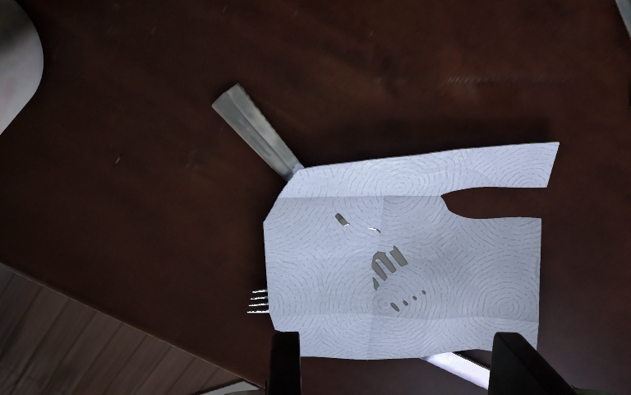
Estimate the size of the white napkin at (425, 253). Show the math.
Real size ≈ 16.2 cm
Edges: (265, 263), (540, 246)
Size in the image = √((540 − 265)² + (263 − 246)²) = 276 px
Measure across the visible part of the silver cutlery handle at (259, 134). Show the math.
Real size ≈ 1.6 cm
Edges: (249, 144), (270, 124)
Size in the image = √((270 − 249)² + (144 − 124)²) = 29 px
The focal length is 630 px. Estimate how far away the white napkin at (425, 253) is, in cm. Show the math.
Depth = focal length × real size / size in the image = 630 × 16.2 / 276 = 37.0 cm
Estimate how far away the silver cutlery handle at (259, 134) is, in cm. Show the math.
Depth = focal length × real size / size in the image = 630 × 1.6 / 29 = 34.8 cm
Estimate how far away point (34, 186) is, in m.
0.340
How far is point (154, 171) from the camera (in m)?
0.341
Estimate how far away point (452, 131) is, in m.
0.341
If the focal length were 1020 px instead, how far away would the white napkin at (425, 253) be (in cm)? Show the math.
Depth = focal length × real size / size in the image = 1020 × 16.2 / 276 = 59.9 cm
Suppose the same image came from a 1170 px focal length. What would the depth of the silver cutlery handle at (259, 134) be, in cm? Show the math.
Depth = focal length × real size / size in the image = 1170 × 1.6 / 29 = 64.6 cm
